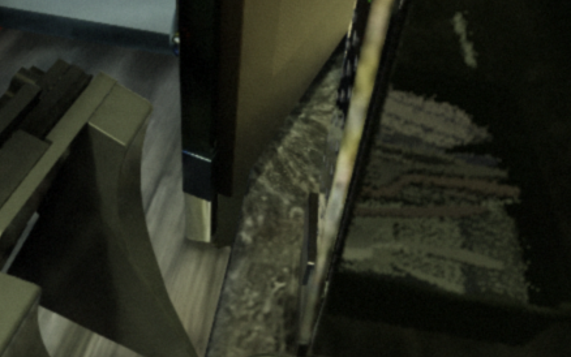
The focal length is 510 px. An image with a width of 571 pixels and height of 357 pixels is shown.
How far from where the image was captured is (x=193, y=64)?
13.88 inches

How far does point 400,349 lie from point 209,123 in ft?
0.688

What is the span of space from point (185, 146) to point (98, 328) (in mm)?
219

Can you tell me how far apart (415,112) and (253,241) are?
0.895ft

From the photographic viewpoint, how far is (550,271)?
281 mm

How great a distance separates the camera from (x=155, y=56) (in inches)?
79.57

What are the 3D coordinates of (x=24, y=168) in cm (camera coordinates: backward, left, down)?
(-12.0, 5.8, -0.3)

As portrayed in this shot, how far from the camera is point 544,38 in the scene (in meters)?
0.187

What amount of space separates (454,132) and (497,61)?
0.129ft

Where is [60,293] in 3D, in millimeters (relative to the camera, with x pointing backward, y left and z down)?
(-196, 79, 40)

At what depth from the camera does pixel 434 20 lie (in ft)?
0.622

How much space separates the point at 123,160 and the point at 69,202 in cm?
2.9

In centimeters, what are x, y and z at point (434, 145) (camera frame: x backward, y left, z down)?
(-23.2, -6.9, -1.6)

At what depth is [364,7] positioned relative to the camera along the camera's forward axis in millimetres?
247

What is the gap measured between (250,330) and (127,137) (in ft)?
0.978

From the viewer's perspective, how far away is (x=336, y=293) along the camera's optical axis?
1.066 ft

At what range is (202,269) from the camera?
1375 mm

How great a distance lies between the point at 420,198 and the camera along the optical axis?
257 mm
